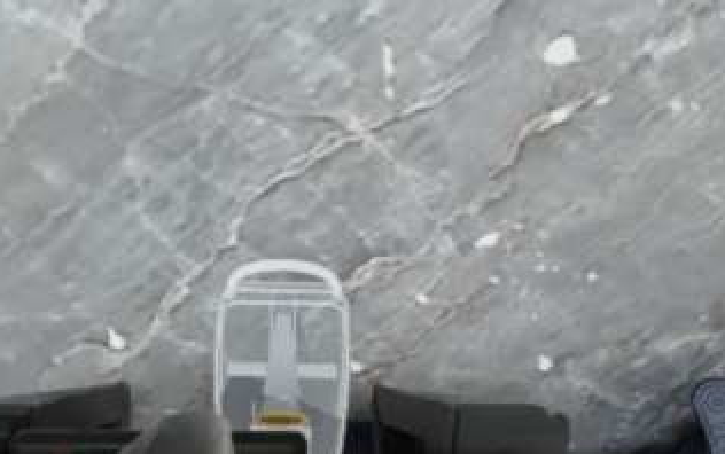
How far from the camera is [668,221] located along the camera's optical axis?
0.743ft

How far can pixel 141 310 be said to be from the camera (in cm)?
22.0

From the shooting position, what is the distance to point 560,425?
5.33 inches

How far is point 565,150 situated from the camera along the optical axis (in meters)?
0.22

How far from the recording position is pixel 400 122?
0.21 m

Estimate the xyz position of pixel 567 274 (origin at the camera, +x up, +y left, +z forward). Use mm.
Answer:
(-16, -62, 230)

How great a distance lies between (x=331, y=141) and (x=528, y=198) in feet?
0.20

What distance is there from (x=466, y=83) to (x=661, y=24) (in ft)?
0.17

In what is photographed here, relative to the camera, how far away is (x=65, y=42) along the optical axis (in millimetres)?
191

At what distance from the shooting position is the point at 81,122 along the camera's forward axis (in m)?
0.20

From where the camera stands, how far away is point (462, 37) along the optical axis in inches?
7.94

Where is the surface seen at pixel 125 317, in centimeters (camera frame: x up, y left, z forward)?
(-2.9, 7.7, 22.1)

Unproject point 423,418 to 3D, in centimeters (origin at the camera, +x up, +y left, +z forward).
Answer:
(-4.1, -1.3, 15.2)

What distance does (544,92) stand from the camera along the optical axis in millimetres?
209

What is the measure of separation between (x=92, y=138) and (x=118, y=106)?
0.01 metres
